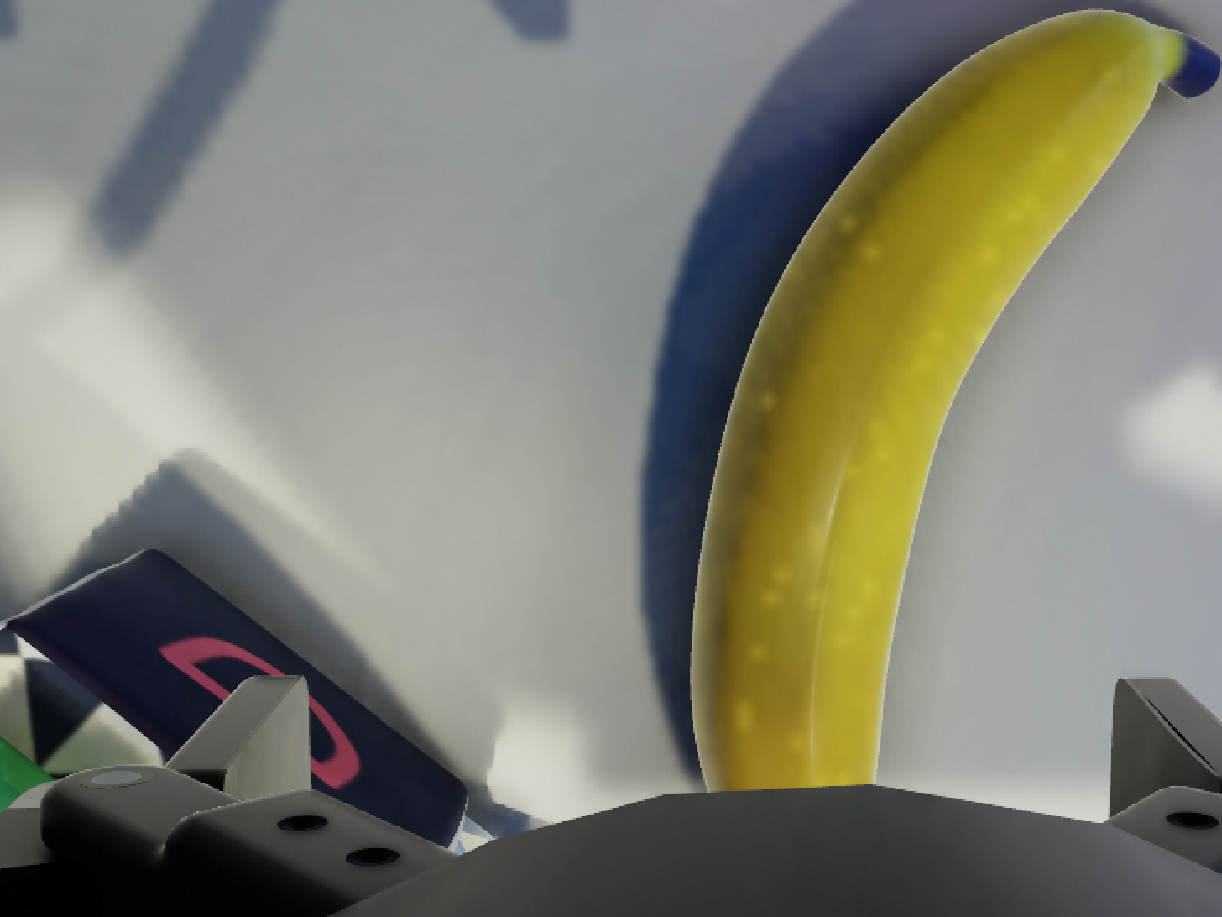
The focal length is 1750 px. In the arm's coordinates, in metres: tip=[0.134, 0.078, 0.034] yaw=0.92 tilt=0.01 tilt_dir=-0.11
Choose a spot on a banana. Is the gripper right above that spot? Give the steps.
Banana: pixel (966, 175)
Going straight down, the gripper lands at: (679, 529)
Error right in the image ≈ 0.045 m
Error up in the image ≈ 0.066 m
Image right, in the arm's axes = (cos(yaw), sin(yaw)) = (cos(0.92), sin(0.92)) = (0.606, 0.796)
Image up, in the arm's axes = (-sin(yaw), cos(yaw)) = (-0.796, 0.606)
Move = error right × image right + error up × image up = 0.045 × (0.606, 0.796) + 0.066 × (-0.796, 0.606) = (-0.025, 0.076) m
Goal = tip + move = (0.134, 0.078) + (-0.025, 0.076) = (0.109, 0.154) m
Distance to move = √((-0.025)² + 0.076²) = 0.080 m
Lined up (within 0.02 m)? 0.080 ≥ 0.02, so no
